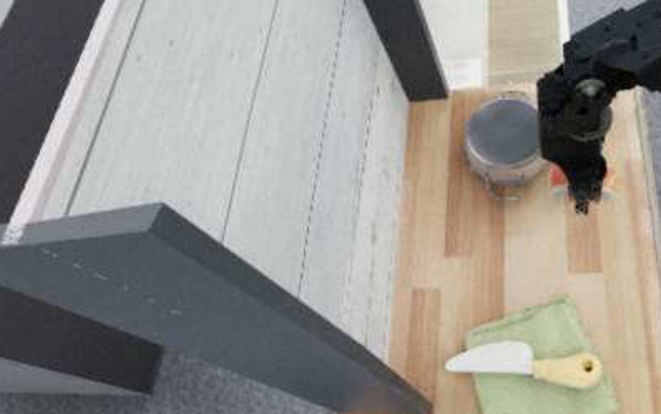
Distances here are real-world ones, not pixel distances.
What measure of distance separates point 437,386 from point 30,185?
0.414 meters

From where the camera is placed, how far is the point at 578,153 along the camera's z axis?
1.483 ft

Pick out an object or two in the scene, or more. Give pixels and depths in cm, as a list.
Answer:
- green towel [512, 401]: 52.2 cm
- knife [495, 361]: 53.5 cm
- silver metal pot [500, 158]: 59.2 cm

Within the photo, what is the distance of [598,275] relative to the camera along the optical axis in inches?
21.31

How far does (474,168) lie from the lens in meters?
0.627

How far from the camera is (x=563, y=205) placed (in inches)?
22.84

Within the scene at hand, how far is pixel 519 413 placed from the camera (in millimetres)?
516

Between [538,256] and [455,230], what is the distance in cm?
8.8

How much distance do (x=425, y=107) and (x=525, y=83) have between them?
11.6 centimetres

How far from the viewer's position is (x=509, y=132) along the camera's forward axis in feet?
1.970

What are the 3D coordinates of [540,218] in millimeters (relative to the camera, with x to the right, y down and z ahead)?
(209, 12, 584)

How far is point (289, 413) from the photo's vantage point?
1.236 meters

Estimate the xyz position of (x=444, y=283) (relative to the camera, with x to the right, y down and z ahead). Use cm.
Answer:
(11.3, 7.4, 59.5)

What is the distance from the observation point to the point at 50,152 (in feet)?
0.797
